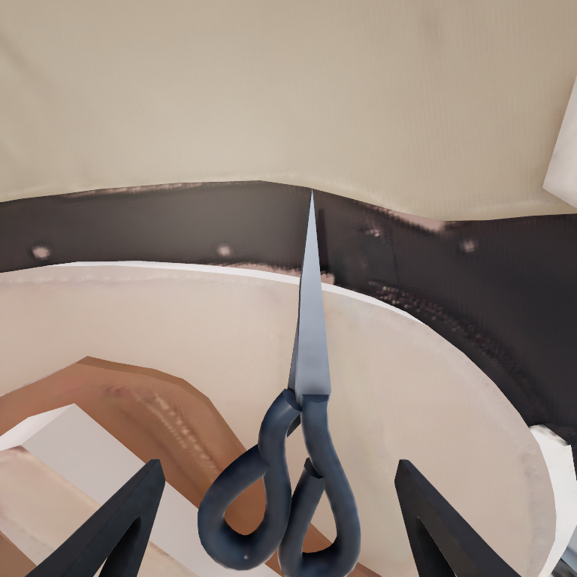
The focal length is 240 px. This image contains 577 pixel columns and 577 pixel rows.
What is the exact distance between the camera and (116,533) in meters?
0.07

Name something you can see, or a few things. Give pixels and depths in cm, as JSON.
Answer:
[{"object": "blue scissors", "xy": [309, 363], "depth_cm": 12.5}]

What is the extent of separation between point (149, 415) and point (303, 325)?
0.334ft

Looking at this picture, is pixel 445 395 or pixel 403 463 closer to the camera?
pixel 403 463

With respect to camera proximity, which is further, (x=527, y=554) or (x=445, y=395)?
(x=527, y=554)

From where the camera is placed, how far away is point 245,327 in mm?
130

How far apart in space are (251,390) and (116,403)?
0.245ft

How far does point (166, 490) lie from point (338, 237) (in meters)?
0.18

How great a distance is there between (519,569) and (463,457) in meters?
0.11

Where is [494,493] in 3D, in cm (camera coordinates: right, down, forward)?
(13.0, 12.9, 15.2)

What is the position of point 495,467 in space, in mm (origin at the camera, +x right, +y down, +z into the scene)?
(127, 110, 147)

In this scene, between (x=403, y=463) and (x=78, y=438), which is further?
(x=78, y=438)

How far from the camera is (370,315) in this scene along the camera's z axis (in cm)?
12.8

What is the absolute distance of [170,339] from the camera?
0.437ft

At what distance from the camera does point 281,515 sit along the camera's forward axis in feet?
0.43

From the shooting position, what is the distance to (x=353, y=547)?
0.14 meters

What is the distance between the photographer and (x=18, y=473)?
0.364 feet

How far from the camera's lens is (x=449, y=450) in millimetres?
145
